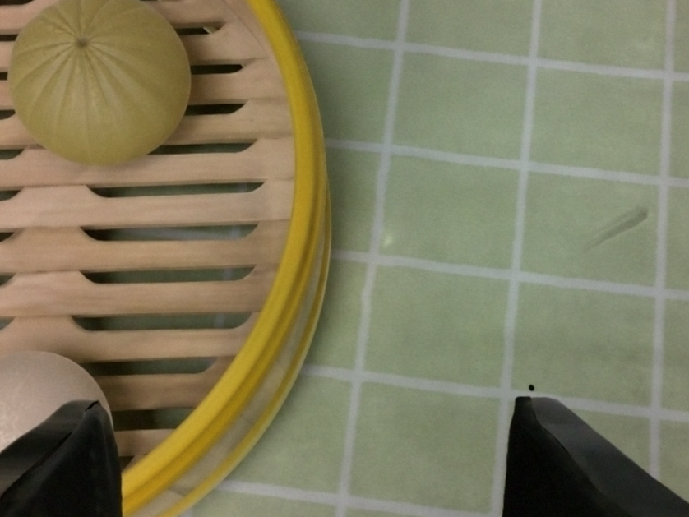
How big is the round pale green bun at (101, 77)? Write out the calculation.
Physical size ≈ 5.2 cm
Opposite edges: (21, 122), (178, 35)
Size in pixels = √((178 - 21)² + (122 - 35)²) = 179 px
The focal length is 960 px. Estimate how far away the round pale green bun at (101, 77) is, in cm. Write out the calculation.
Depth = focal length · physical size / size in pixels = 960 · 5.2 / 179 = 27.9 cm
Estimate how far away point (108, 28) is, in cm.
26.9
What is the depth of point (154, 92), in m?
0.273
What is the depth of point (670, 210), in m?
0.322
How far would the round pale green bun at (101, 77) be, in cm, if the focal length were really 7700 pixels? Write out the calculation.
Depth = focal length · physical size / size in pixels = 7700 · 5.2 / 179 = 223.7 cm
